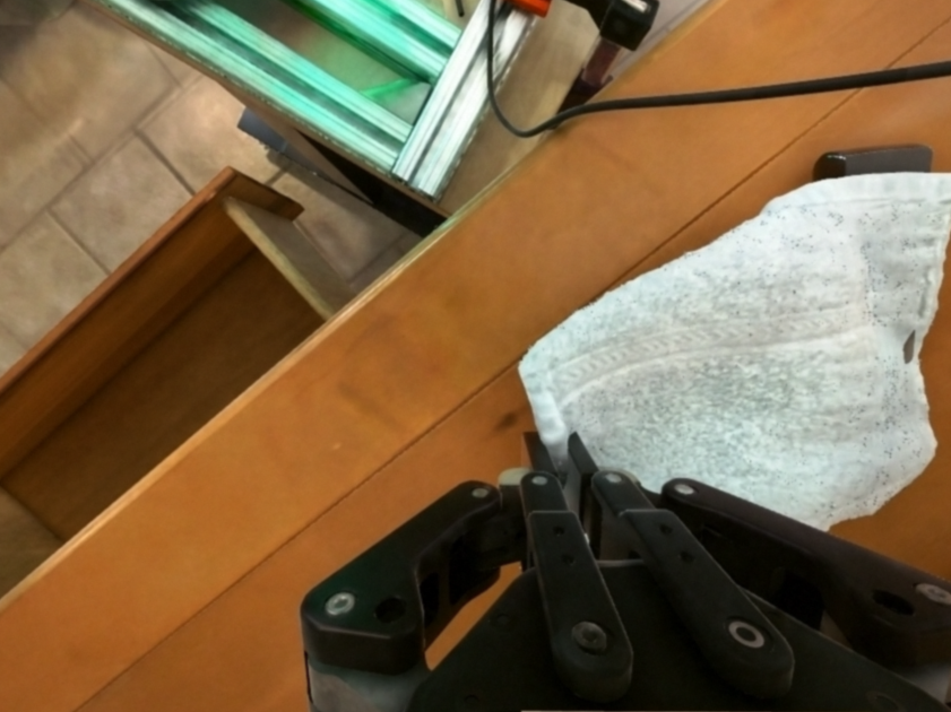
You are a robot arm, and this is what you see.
sideways and vertical correction to aim the gripper at the black remote control?
(A) 6.6 in left, 4.9 in up
(B) 6.6 in right, 4.9 in up
(C) 6.6 in left, 4.9 in down
(D) 6.6 in right, 4.9 in down
=> (B) 6.6 in right, 4.9 in up
Project the fingertip-to-black remote control vector onto the approach axis: how long is it?
(A) 2.3 in
(B) 3.6 in
(C) 5.5 in
=> (A) 2.3 in
